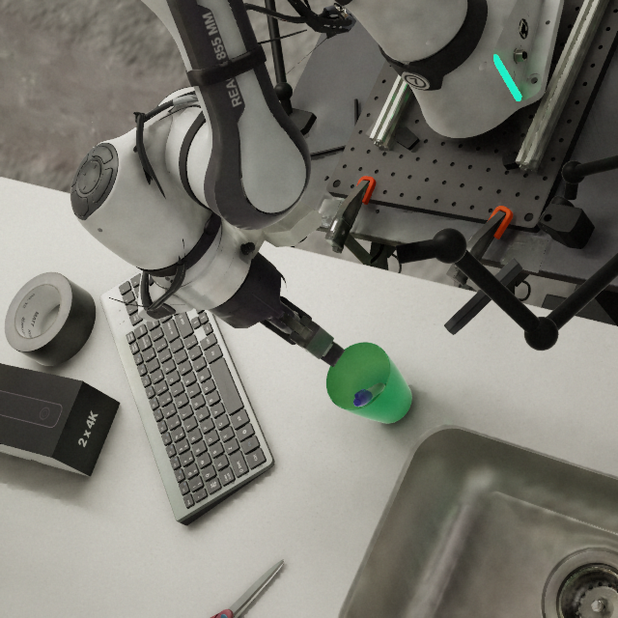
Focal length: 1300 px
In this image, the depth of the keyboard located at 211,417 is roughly 5.1 feet.
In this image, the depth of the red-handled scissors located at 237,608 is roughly 4.7 feet.
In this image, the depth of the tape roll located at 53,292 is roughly 5.8 feet.
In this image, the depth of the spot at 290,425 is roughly 4.9 feet.
